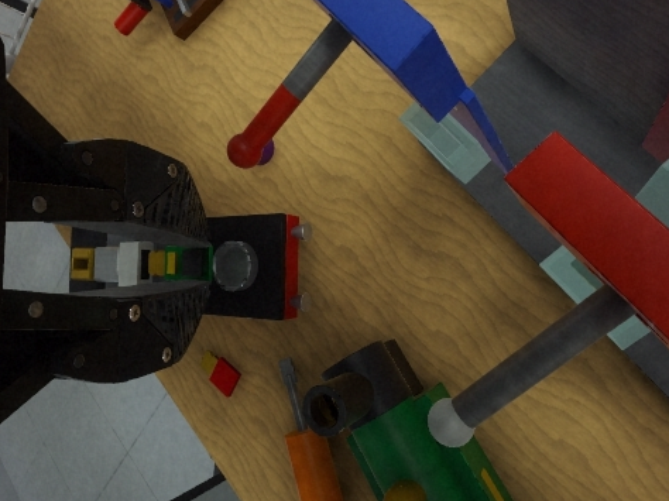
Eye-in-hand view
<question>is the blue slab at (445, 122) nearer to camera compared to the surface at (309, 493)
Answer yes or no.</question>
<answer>Yes.</answer>
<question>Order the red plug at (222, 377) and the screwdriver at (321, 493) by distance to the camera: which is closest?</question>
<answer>The screwdriver.</answer>
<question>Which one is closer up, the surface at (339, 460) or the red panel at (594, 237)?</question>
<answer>The red panel at (594, 237).</answer>
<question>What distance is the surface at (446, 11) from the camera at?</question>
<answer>20.3 centimetres.</answer>
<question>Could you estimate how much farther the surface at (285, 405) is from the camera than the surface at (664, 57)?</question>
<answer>13.1 centimetres.</answer>
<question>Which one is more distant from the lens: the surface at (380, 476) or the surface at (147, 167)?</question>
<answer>The surface at (380, 476).</answer>
